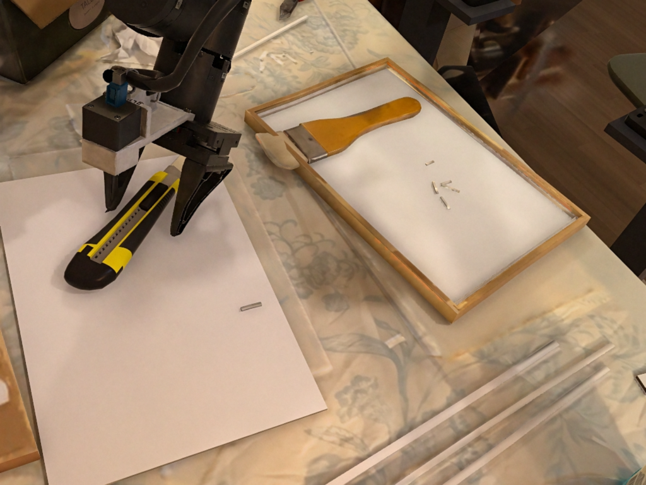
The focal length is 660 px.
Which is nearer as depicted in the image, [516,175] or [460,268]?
[460,268]

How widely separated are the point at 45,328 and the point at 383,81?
1.523ft

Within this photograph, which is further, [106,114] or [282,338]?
[282,338]

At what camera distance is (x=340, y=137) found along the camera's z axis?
0.683m

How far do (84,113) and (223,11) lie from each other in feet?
0.401

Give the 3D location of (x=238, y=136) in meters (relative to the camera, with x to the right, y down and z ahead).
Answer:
(-0.072, -0.091, 0.568)

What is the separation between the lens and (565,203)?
67.6cm

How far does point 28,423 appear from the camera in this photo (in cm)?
44.0

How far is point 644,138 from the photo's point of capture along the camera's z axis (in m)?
0.781

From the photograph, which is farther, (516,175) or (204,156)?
(516,175)

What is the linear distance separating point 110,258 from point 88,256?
1.7 centimetres

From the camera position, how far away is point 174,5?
447 mm

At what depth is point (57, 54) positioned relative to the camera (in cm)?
70.5

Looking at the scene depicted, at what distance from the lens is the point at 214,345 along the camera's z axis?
515 millimetres

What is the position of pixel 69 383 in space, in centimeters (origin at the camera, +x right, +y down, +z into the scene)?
(-18.2, 10.1, 47.4)

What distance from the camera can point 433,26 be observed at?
1.004 metres

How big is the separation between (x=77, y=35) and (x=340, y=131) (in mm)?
312
